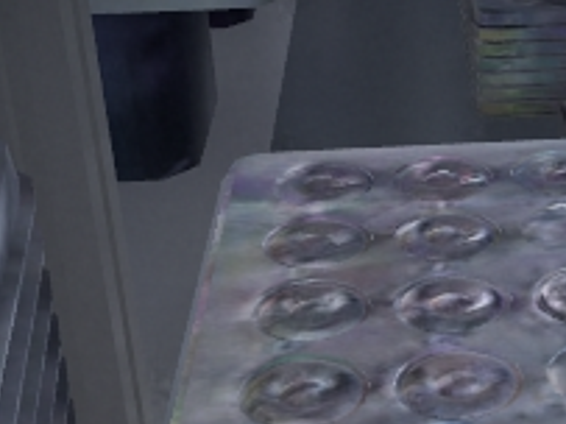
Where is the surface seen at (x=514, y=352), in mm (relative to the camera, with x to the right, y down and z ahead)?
(92, 57, 549)

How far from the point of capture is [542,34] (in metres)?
0.933

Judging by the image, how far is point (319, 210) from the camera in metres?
0.674

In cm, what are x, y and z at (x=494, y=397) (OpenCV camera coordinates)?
(8.0, 7.1, 52.3)

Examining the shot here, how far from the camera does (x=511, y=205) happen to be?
2.170ft

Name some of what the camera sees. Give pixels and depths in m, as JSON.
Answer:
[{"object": "round disc", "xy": [416, 305], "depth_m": 0.587}]

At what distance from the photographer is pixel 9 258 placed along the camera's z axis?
1.177 feet

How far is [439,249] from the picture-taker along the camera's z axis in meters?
0.628

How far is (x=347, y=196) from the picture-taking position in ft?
2.246

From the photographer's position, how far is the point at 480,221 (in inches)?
25.53

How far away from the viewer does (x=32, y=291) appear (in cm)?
37.5

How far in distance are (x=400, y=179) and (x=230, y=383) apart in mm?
185
